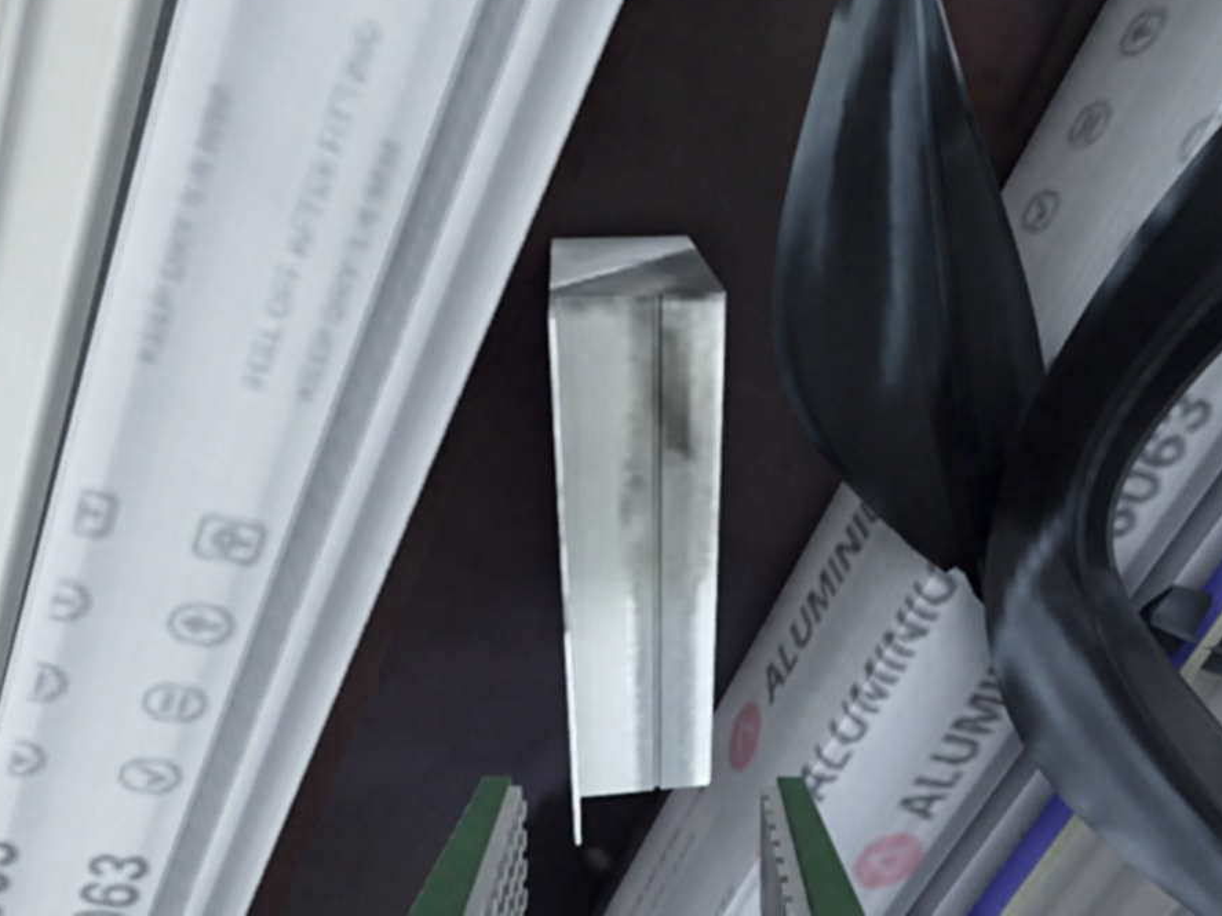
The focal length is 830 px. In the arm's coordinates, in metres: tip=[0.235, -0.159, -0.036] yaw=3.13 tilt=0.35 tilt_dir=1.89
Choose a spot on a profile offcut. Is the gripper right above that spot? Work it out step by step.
Profile offcut: pixel (615, 515)
Where the gripper would land: (628, 701)
Gap right in the picture ≈ -0.002 m
Gap up in the picture ≈ 0.045 m
Picture right, in the arm's axes = (cos(yaw), sin(yaw)) = (cos(3.13), sin(3.13)) = (-1.000, 0.012)
Picture up, in the arm's axes = (-sin(yaw), cos(yaw)) = (-0.012, -1.000)
Move = gap right × picture right + gap up × picture up = -0.002 × (-1.000, 0.012) + 0.045 × (-0.012, -1.000) = (0.001, -0.045) m
Target = tip + move = (0.235, -0.159) + (0.001, -0.045) = (0.236, -0.204) m
Length of the move = √(0.001² + (-0.045)²) = 0.045 m
Lined up (within 0.02 m)? 0.045 ≥ 0.02, so no
